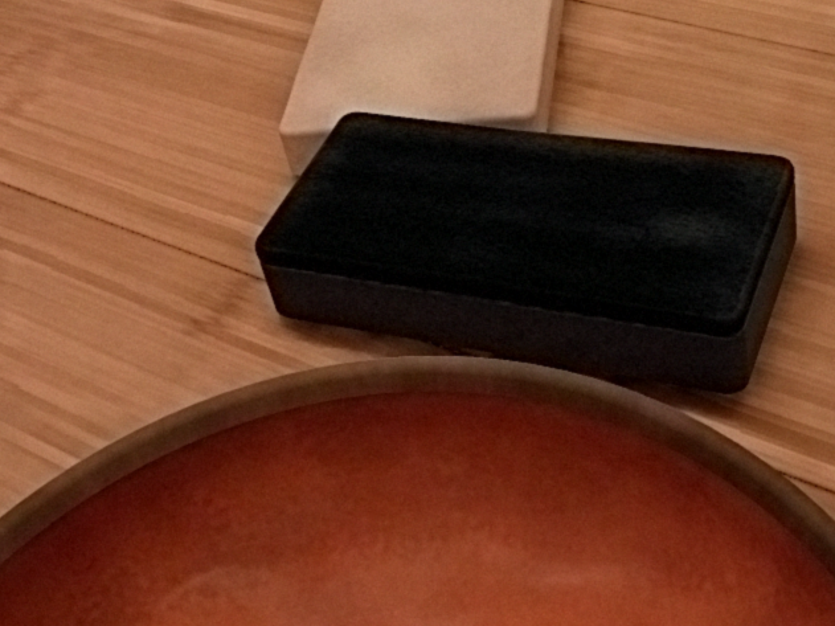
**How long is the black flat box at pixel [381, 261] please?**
133 mm

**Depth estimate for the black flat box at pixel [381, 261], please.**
379 mm

